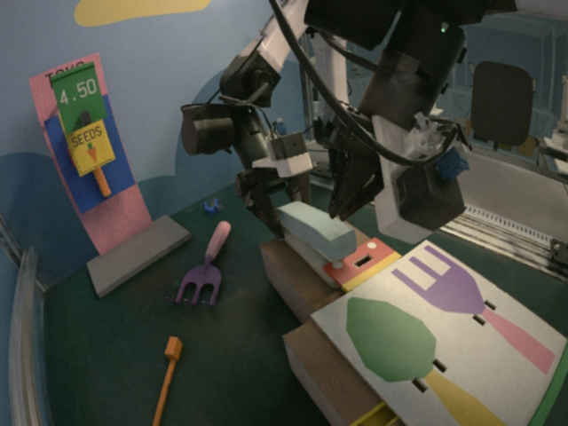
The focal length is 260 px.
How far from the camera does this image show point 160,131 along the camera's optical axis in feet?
1.896

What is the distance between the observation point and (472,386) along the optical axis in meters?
0.140

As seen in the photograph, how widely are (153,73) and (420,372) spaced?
0.713 meters

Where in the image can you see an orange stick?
(172,343)

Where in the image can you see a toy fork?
[205, 272]

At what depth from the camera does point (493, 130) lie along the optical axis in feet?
4.347

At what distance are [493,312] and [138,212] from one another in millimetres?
645

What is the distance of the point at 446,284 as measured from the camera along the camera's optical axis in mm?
235

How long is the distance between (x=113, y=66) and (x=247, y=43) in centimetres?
39.0

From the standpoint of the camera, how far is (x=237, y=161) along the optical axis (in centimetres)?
78.2

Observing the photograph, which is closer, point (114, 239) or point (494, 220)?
point (494, 220)

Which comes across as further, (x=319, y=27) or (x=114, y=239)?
(x=114, y=239)

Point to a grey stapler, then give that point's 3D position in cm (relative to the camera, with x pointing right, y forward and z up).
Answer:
(328, 238), at (4.6, 26.3, -2.6)

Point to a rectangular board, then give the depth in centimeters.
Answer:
[498,360], 14.9 centimeters

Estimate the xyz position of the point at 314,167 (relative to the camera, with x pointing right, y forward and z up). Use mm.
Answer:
(81, 680, 121)

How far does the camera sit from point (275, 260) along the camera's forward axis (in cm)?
33.5

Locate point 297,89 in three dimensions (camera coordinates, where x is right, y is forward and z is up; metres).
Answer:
(0.048, 0.850, 0.436)

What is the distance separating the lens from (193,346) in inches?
12.11

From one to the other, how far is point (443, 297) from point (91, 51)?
2.445 ft

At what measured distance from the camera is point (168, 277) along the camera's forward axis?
1.406ft

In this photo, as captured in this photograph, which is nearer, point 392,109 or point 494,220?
point 392,109
